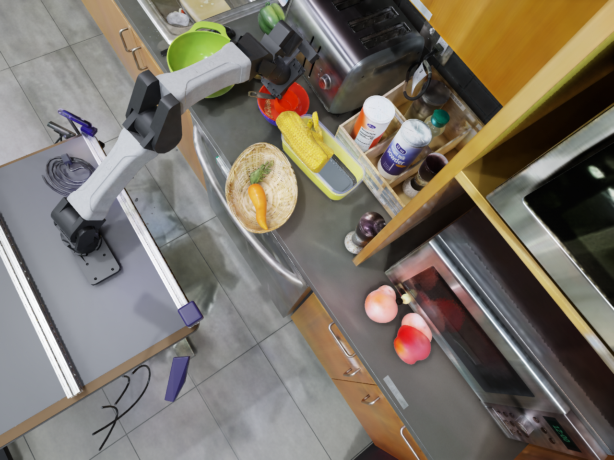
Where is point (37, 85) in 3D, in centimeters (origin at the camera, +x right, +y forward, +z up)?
(-133.6, 196.6, 72.0)

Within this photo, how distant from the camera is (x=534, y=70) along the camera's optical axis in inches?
21.94

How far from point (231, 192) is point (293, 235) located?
0.19 m

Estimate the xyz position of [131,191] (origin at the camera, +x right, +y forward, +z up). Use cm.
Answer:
(-82.3, 186.2, 18.1)

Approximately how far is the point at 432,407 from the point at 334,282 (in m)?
0.36

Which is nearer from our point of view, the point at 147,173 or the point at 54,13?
the point at 147,173

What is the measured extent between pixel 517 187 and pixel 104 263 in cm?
84.6

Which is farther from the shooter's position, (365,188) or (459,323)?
(365,188)

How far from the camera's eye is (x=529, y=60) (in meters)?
0.56

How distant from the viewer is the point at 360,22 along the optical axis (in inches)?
39.81

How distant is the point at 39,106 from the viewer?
1931 mm

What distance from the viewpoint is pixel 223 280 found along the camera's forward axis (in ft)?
5.88

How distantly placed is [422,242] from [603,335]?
0.62 meters

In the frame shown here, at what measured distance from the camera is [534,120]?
0.53 metres

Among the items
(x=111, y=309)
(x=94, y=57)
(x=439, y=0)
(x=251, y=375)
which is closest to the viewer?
(x=439, y=0)

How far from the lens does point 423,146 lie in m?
0.93

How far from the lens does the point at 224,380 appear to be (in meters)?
1.66

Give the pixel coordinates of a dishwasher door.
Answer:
[291, 287]
